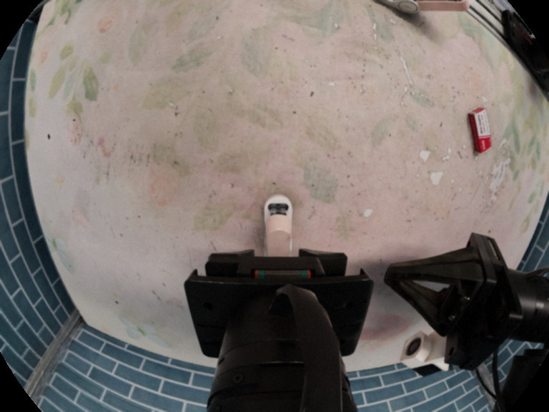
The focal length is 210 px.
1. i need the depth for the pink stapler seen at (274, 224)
16.7 cm
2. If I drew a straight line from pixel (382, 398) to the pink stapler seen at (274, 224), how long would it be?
54.3 cm
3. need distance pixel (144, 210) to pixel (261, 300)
19.2 cm
